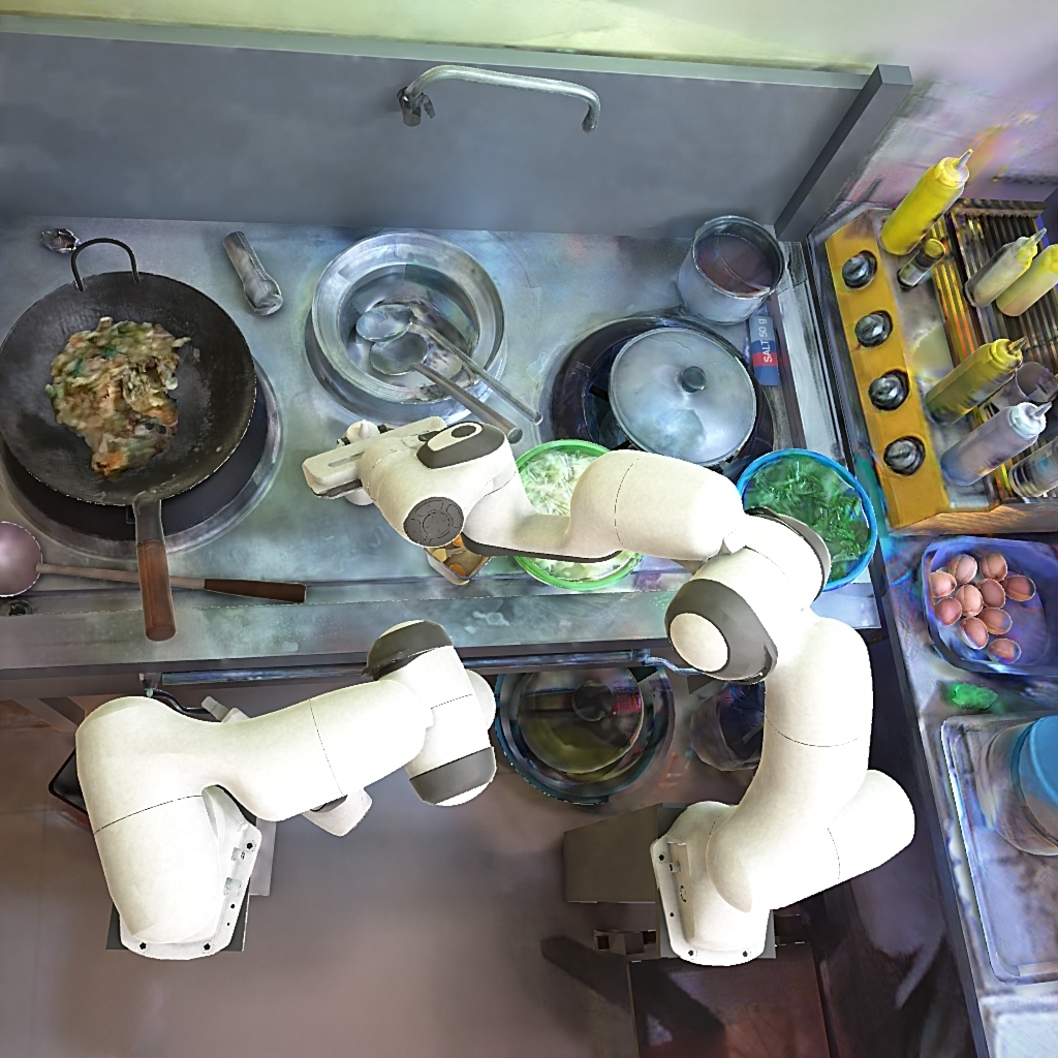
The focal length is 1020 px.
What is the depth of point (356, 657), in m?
1.50
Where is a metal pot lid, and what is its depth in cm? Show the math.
Pixel: (657, 382)
Edges: (608, 375), (756, 413)
Apparent size = √((756 - 608)² + (413 - 375)²) = 153 px
Actual size ≈ 25.0 cm
Distance = focal length × actual size / apparent size = 1020 × 25.0 / 153 = 166.7 cm
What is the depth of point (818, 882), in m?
1.13
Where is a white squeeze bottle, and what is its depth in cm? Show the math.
Pixel: (1018, 435)
Edges: (986, 421), (1010, 458)
Apparent size = √((1010 - 986)² + (458 - 421)²) = 44 px
Actual size ≈ 6.4 cm
Distance = focal length × actual size / apparent size = 1020 × 6.4 / 44 = 148.4 cm
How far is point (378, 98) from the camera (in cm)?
148.6
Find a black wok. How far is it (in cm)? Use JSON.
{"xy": [220, 370], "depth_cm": 154.2}
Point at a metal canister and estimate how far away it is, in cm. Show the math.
Pixel: (715, 284)
Edges: (691, 309), (764, 228)
Apparent size = √((764 - 691)² + (309 - 228)²) = 109 px
Actual size ≈ 19.0 cm
Distance = focal length × actual size / apparent size = 1020 × 19.0 / 109 = 177.8 cm
